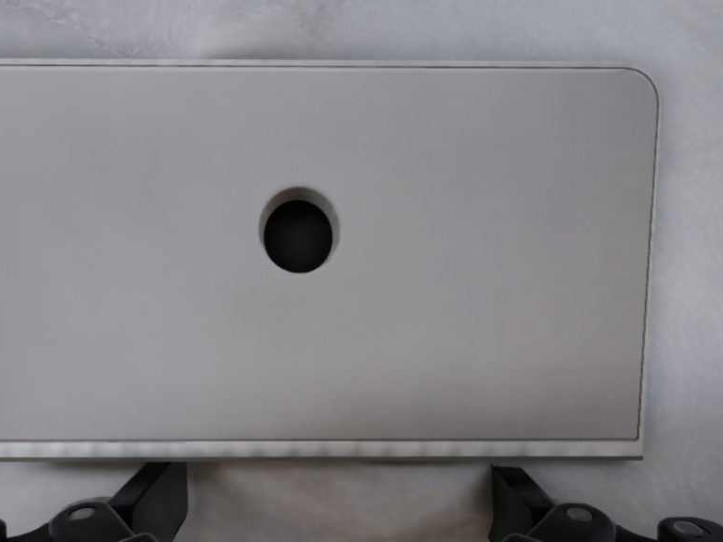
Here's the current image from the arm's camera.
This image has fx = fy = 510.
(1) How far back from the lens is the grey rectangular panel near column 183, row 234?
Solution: Around 12.0 cm
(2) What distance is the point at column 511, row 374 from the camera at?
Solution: Around 12.8 cm
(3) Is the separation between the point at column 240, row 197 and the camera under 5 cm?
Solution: No
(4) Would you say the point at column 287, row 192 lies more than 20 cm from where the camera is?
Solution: No
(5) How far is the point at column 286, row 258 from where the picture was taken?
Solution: Around 13.4 cm
